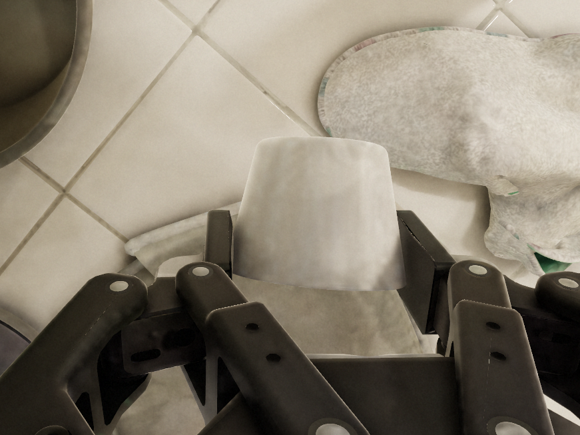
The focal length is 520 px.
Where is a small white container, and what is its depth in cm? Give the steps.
Location: (344, 202)
Endpoints: (239, 212), (396, 214)
Size in pixels = sqrt((396 - 239)^2 + (214 - 212)^2) = 157 px
Real size: about 4.5 cm
Depth = focal length * real size / size in pixels = 520 * 4.5 / 157 = 14.9 cm
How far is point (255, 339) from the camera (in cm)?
9.1
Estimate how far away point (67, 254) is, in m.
0.287
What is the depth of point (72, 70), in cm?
20.3
